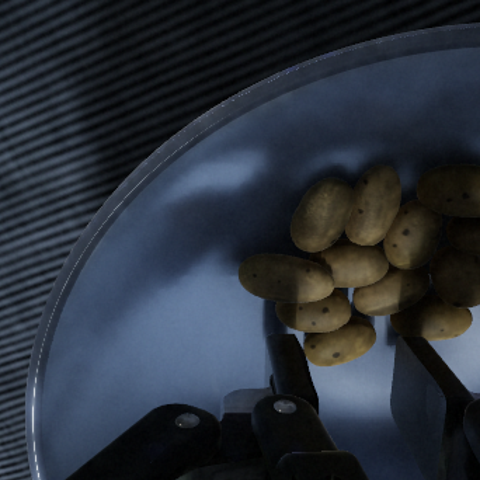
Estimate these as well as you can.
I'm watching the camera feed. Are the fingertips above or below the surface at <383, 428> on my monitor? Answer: above
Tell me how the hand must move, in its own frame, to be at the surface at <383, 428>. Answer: right 16mm, then down 26mm, then forward 13mm
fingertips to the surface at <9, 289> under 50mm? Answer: no
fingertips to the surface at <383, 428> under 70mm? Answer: yes
